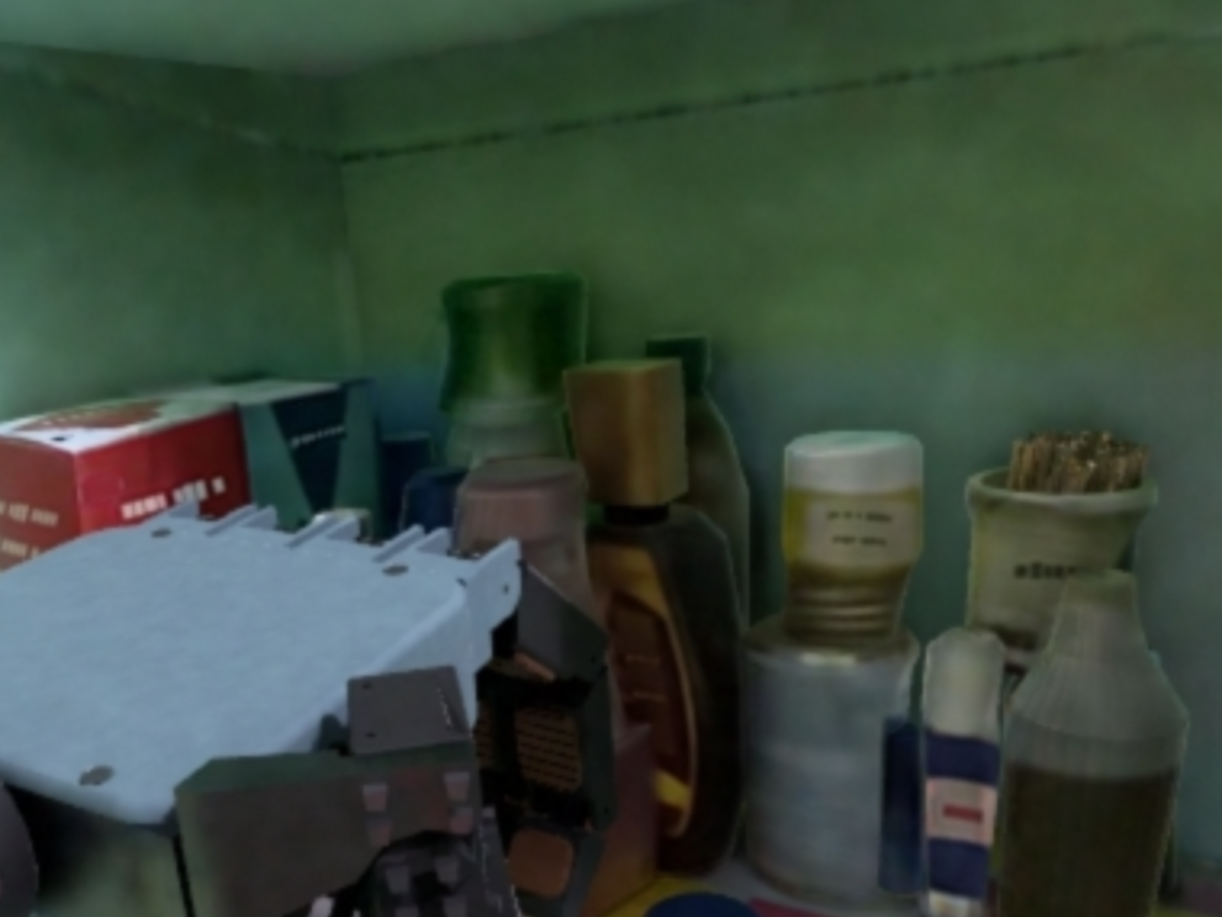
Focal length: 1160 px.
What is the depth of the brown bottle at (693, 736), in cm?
38.7
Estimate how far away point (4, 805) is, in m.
0.179
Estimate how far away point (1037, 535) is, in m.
0.325
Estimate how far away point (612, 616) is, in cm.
36.6
